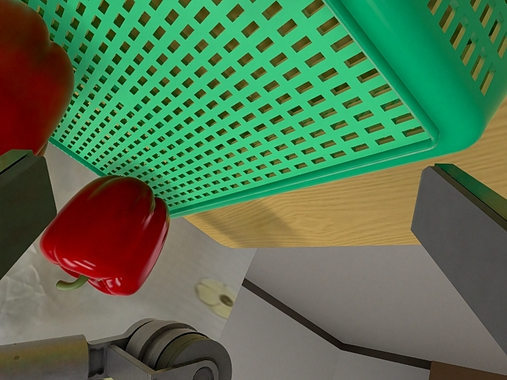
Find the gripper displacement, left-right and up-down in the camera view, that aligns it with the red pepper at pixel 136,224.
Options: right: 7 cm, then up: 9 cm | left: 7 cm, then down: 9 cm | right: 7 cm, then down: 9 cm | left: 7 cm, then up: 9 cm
left: 7 cm, then down: 9 cm
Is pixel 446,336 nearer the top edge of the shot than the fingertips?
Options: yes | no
no
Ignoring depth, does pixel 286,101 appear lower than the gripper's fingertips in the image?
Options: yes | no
no
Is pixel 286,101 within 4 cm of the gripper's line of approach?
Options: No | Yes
Yes
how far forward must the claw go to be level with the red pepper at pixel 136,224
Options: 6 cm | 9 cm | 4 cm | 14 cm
14 cm
